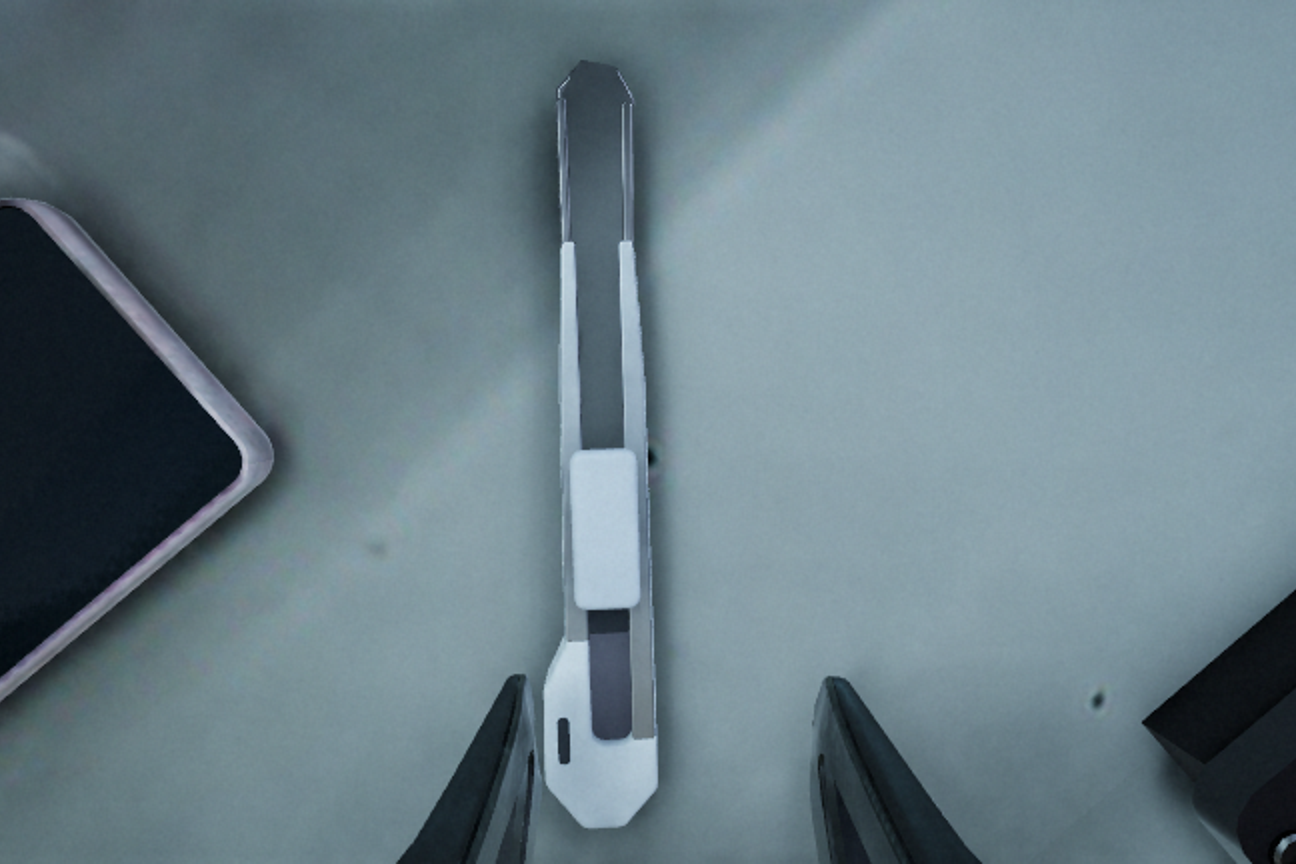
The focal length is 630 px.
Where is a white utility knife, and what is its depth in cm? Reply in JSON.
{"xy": [585, 755], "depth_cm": 14.0}
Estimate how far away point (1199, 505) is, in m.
0.15
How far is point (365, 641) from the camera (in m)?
0.15
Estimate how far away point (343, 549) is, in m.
0.14
